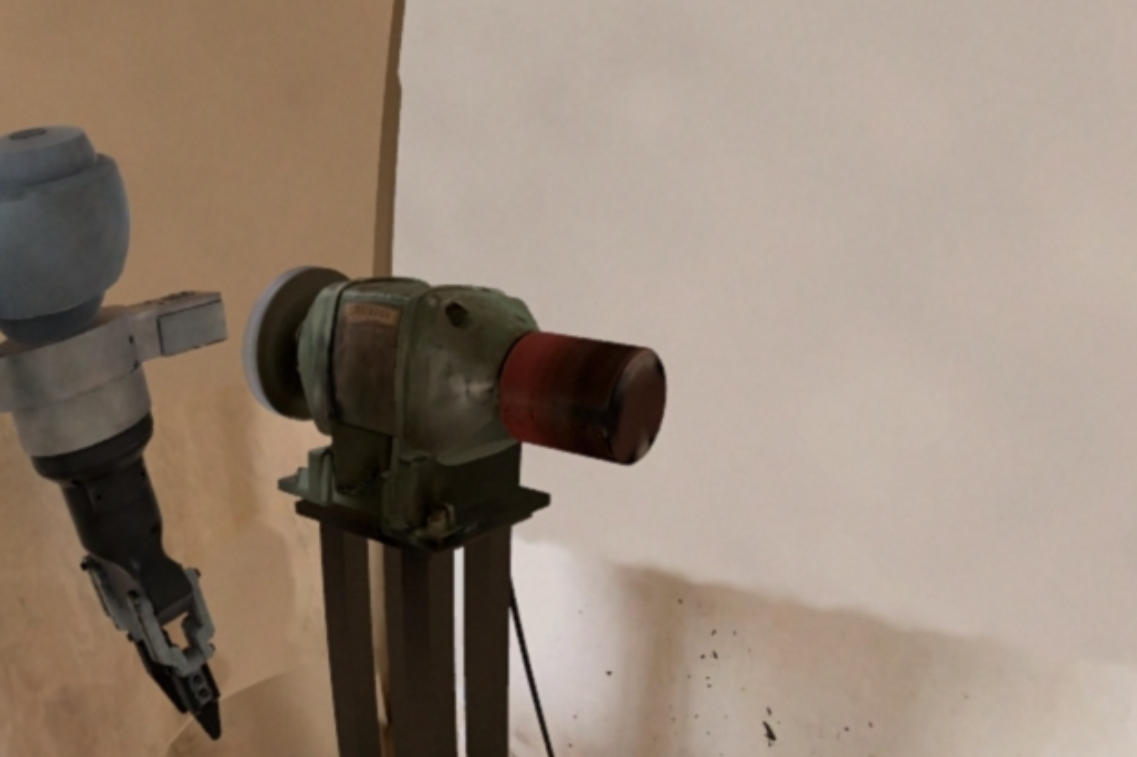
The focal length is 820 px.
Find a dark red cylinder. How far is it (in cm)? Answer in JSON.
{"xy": [608, 405], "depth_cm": 50.1}
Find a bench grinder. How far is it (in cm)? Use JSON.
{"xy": [449, 458], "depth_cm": 56.9}
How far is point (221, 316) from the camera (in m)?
0.387
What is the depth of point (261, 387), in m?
0.626
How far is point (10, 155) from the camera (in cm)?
25.3
